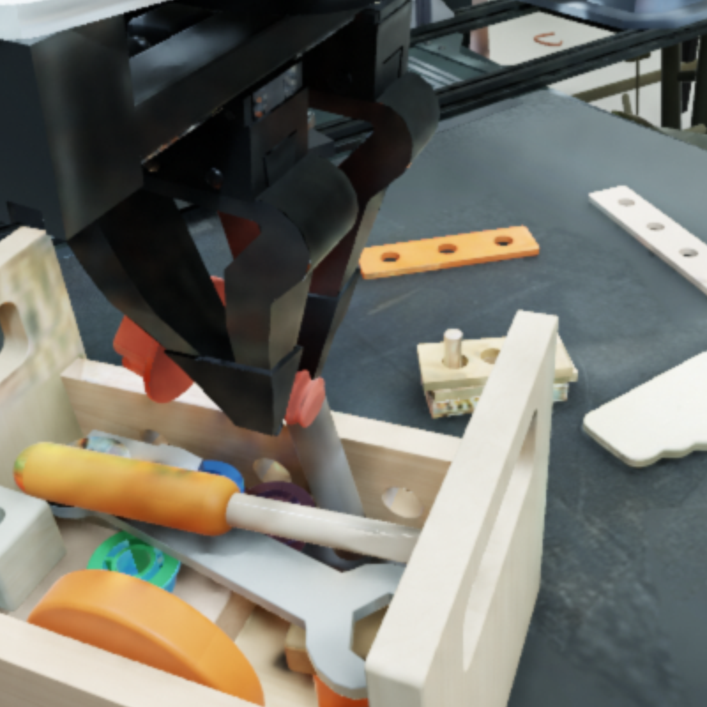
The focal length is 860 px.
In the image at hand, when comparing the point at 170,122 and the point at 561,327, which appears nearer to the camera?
the point at 170,122

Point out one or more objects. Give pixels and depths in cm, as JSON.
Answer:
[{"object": "orange wheel", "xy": [121, 607], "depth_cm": 23.0}, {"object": "orange screwdriver handle", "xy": [114, 485], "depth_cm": 28.8}]

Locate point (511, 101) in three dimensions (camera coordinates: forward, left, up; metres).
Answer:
(0.724, -0.135, 0.215)

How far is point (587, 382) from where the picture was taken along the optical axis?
0.425m

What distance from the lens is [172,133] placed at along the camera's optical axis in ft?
0.364

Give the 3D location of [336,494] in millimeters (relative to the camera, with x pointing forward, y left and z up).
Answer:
(287, 6, -47)

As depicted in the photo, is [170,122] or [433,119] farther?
[433,119]

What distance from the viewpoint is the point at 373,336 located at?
1.534 feet

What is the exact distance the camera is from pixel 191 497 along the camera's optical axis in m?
0.279

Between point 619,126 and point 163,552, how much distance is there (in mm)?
526

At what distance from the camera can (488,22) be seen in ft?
2.948

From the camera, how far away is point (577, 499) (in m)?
0.364

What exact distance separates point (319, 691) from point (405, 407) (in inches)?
6.65

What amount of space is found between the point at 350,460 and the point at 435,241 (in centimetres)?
26.0

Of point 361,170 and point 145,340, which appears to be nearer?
point 361,170

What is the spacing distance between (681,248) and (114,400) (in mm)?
346

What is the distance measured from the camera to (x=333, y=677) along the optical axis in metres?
0.246

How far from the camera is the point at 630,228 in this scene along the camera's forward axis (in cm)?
53.3
